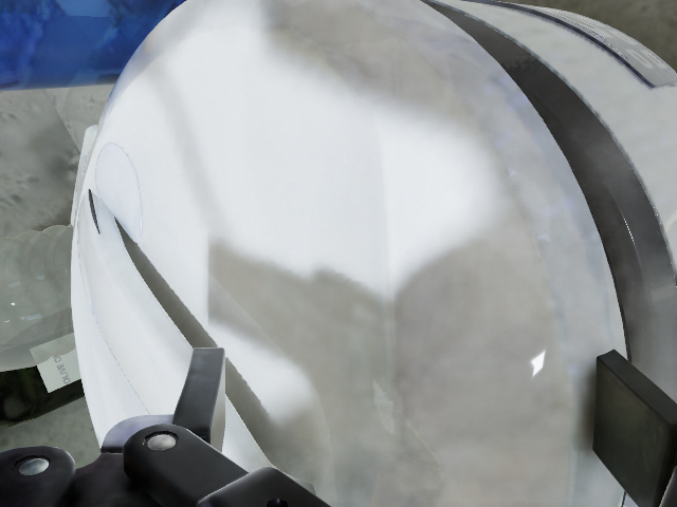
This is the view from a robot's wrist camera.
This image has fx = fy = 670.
The camera depth at the spot at pixel 66,160 is 27.6 inches.
Of the spot at pixel 165,499 and the spot at pixel 365,437, the one sitting further away is the spot at pixel 365,437.
The spot at pixel 41,225 and the spot at pixel 66,160 sit about 3.5 inches from each other.
The spot at pixel 623,163 sits 8.2 inches from the camera.
The distance from the camera to the spot at pixel 41,225 is 25.5 inches.
Measured from the camera, the spot at pixel 13,125 is 26.7 inches away.
The estimated depth of the spot at pixel 363,458 from the camera is 6.8 inches.
